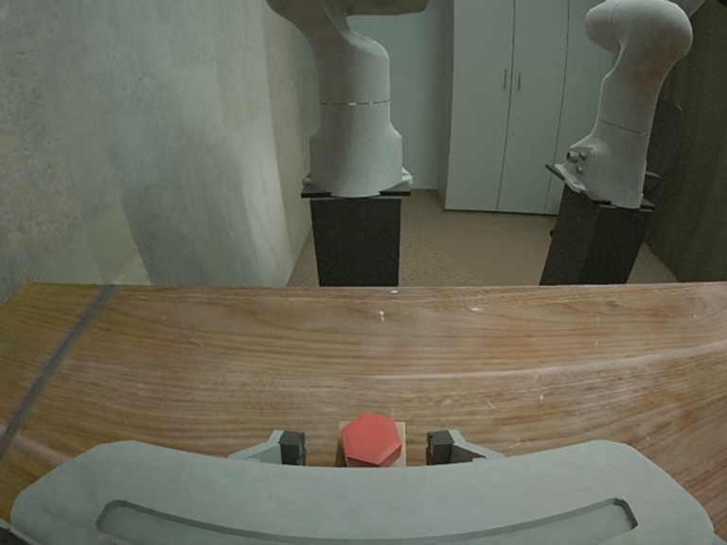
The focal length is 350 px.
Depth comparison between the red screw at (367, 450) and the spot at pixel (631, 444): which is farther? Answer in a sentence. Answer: As for the red screw at (367, 450) and the spot at pixel (631, 444), the farther away is the spot at pixel (631, 444).
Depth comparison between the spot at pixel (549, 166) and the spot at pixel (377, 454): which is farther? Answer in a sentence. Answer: As for the spot at pixel (549, 166) and the spot at pixel (377, 454), the farther away is the spot at pixel (549, 166).
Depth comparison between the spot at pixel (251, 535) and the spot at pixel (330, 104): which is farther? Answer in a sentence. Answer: As for the spot at pixel (251, 535) and the spot at pixel (330, 104), the farther away is the spot at pixel (330, 104).
